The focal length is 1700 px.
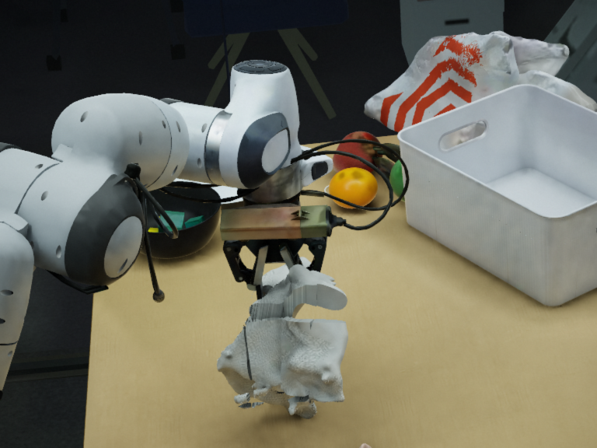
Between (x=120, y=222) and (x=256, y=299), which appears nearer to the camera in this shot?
(x=120, y=222)

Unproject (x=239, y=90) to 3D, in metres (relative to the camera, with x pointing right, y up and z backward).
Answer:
(-0.075, 0.167, -2.137)

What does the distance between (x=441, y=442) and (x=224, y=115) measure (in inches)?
20.96

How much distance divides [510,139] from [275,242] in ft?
2.374

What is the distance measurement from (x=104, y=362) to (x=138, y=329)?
0.094m

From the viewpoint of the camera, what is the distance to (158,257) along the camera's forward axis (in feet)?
8.987

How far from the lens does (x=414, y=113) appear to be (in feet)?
10.032

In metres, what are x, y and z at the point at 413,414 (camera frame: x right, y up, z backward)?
(0.158, -0.261, -2.326)

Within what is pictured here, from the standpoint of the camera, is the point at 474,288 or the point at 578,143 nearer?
the point at 474,288

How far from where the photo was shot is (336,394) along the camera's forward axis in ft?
7.172

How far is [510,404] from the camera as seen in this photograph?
233.0 centimetres

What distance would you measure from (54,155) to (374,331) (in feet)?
2.733

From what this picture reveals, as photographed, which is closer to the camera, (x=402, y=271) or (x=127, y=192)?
(x=127, y=192)

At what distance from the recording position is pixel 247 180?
2.104 meters

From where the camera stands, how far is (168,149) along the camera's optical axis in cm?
187.6

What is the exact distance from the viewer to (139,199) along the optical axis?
1.819 m

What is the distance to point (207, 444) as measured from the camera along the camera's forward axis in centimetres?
230.4
